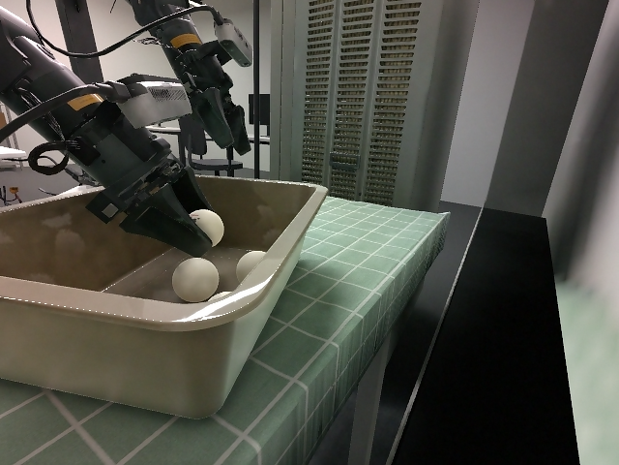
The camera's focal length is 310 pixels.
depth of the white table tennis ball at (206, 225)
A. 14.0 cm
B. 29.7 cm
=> B.
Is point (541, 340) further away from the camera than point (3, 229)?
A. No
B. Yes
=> B.
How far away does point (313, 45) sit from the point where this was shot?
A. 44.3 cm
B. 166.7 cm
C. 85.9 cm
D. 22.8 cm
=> C.
